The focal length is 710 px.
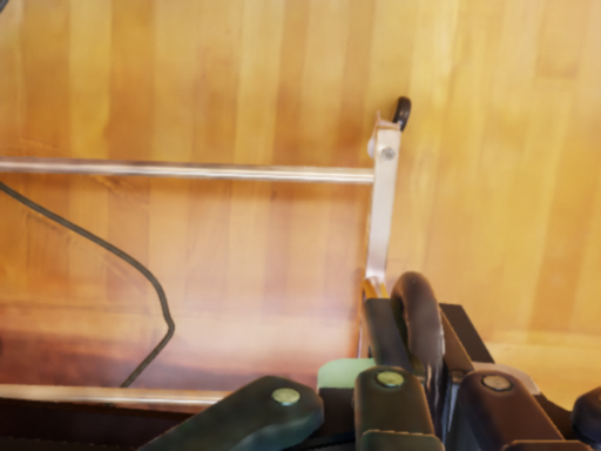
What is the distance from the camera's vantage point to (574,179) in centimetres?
93.7

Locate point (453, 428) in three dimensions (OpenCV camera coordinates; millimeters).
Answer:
(28, 37, 131)

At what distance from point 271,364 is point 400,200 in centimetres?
29.1

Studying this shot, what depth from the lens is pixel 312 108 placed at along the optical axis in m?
0.907

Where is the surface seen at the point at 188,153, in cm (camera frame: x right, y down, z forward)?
(-14.4, -9.3, 91.8)

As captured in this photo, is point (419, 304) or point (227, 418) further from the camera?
point (419, 304)

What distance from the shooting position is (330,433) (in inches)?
4.64

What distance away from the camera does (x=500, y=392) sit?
12.1cm

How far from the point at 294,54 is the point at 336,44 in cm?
5.4

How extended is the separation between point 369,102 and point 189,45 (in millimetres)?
235

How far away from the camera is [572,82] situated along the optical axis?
90.5 centimetres

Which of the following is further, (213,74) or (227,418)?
(213,74)

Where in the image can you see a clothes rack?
[379,234]

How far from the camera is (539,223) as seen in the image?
0.952m

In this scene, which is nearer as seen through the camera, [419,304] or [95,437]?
[419,304]

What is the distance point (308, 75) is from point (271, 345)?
1.213ft

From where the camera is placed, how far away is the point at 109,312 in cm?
97.2

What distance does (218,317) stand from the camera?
97.7 cm
